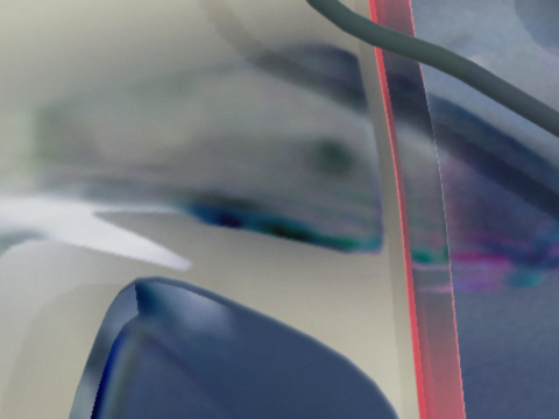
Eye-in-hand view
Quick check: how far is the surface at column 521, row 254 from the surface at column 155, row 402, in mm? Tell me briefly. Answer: 61 mm
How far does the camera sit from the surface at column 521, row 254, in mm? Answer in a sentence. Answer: That's 122 mm.
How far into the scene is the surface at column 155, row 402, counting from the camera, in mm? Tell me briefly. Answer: 102 mm, roughly.
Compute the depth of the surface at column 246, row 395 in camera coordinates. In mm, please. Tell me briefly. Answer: Approximately 102 mm.
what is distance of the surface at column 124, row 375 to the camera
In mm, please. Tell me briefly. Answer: 103 mm.
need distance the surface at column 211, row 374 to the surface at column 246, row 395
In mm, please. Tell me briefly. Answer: About 5 mm, straight-line.
